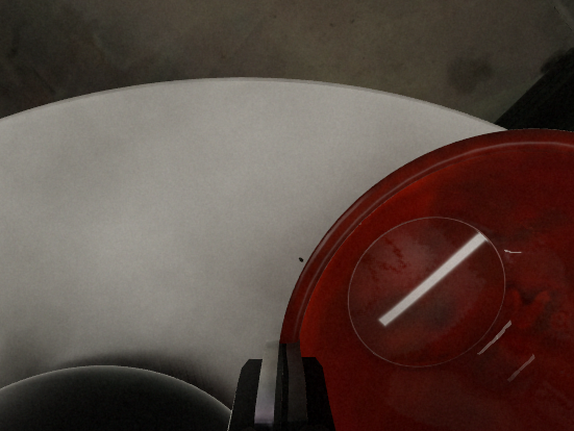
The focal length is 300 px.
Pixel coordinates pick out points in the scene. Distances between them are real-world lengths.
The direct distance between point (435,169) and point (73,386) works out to twenty centimetres.
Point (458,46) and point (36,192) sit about one hundred seven centimetres from each other.
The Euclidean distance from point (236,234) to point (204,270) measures three centimetres.
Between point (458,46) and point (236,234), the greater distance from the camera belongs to point (458,46).
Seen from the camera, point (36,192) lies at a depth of eighteen centimetres.
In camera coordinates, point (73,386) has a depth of sixteen centimetres.
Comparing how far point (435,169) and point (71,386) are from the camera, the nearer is point (435,169).
